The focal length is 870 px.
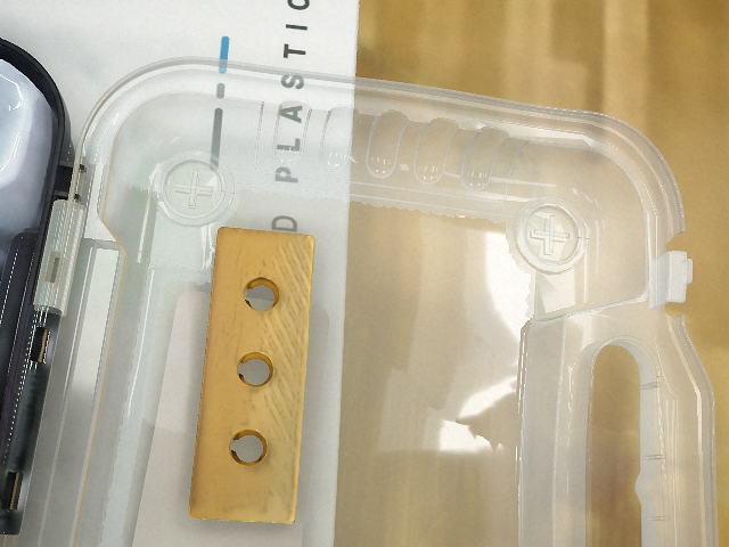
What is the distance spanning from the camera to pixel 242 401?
331 mm

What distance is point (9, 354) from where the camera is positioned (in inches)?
12.29

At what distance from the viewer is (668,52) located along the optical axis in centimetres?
54.4

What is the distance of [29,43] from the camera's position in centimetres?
38.1

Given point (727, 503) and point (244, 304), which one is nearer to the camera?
point (244, 304)

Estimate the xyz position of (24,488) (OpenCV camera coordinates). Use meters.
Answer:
(-0.113, 0.072, 0.289)

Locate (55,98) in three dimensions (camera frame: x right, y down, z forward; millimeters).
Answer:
(-117, -66, 328)

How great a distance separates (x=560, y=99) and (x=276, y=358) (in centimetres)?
28.1

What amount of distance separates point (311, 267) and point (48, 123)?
11.4cm

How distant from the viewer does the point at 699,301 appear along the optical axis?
0.501 meters

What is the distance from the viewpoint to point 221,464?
0.324 meters

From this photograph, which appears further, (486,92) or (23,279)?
(486,92)

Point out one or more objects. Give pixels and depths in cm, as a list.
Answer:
- brown wooden block [237, 339]: 33.8 cm

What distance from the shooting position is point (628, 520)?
462mm

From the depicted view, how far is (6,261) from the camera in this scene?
32.5 centimetres

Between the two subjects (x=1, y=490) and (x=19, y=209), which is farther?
(x=19, y=209)

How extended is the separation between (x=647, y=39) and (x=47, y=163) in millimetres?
384
